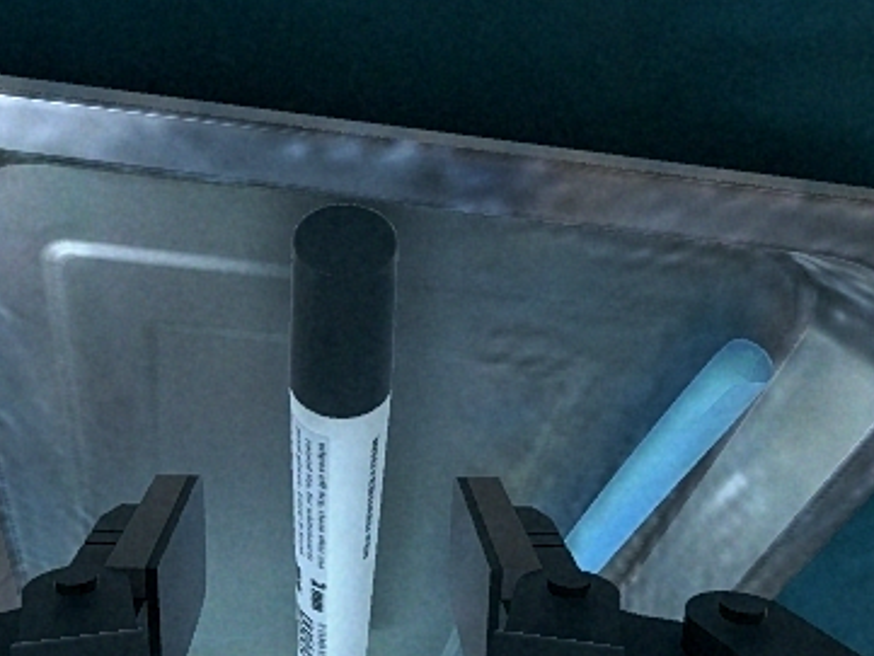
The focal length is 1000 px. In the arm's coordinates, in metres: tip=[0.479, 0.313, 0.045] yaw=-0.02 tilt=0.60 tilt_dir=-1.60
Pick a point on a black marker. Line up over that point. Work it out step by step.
Black marker: pixel (345, 463)
Where the gripper would land: (330, 443)
Offset right in the image: about 0.003 m
Offset up in the image: about -0.005 m
Image right, in the arm's axes = (cos(yaw), sin(yaw)) = (cos(-0.02), sin(-0.02)) = (1.000, -0.020)
Image up, in the arm's axes = (-sin(yaw), cos(yaw)) = (0.020, 1.000)
Move = offset right * image right + offset up * image up = 0.003 * (1.000, -0.020) + (-0.005) * (0.020, 1.000) = (0.003, -0.005) m
Target = tip + move = (0.479, 0.313) + (0.003, -0.005) = (0.482, 0.308) m
Length of the move = sqrt(0.003^2 + (-0.005)^2) = 0.006 m
Already lined up (within 0.02 m)? 0.006 < 0.02, so yes
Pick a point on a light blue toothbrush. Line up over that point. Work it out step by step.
Light blue toothbrush: pixel (681, 434)
Where the gripper would land: (330, 443)
Offset right in the image: about 0.063 m
Offset up in the image: about -0.006 m
Image right, in the arm's axes = (cos(yaw), sin(yaw)) = (cos(-0.02), sin(-0.02)) = (1.000, -0.020)
Image up, in the arm's axes = (-sin(yaw), cos(yaw)) = (0.020, 1.000)
Move = offset right * image right + offset up * image up = 0.063 * (1.000, -0.020) + (-0.006) * (0.020, 1.000) = (0.063, -0.007) m
Target = tip + move = (0.479, 0.313) + (0.063, -0.007) = (0.542, 0.306) m
Length of the move = sqrt(0.063^2 + (-0.007)^2) = 0.063 m
Already lined up (within 0.02 m)? 0.063 >= 0.02, so no
